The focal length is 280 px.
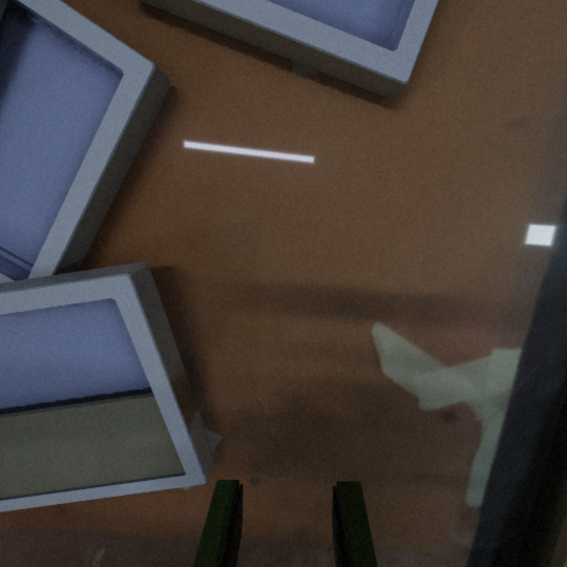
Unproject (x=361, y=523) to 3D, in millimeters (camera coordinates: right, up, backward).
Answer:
(21, -63, -77)

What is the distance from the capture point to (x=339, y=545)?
7.4 centimetres

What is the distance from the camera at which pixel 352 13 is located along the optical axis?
0.372 feet

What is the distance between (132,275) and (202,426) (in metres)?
0.09

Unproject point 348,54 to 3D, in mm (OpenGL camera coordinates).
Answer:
(26, 91, -105)

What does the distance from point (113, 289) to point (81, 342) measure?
0.05 meters

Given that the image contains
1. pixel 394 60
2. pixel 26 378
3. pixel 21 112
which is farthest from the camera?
pixel 26 378

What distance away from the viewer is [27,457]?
15.2 cm

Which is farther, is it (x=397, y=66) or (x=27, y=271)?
(x=27, y=271)

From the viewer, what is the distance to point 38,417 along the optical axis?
0.466 feet

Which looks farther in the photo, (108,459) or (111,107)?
(108,459)

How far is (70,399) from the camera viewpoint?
154mm

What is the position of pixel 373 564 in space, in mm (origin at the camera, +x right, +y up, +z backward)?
(22, -66, -69)

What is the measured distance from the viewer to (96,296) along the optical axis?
0.12m

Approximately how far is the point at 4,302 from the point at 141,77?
10.4cm

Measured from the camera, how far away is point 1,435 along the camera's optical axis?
0.15 metres

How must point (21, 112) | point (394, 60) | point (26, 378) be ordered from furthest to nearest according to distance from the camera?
point (26, 378)
point (21, 112)
point (394, 60)

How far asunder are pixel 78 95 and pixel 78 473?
0.18 m

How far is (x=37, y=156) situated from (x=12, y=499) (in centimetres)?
17.7

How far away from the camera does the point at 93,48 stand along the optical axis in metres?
0.11

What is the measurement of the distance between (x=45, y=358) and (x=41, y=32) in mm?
146

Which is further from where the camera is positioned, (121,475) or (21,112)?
(121,475)

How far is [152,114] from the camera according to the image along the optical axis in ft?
0.41
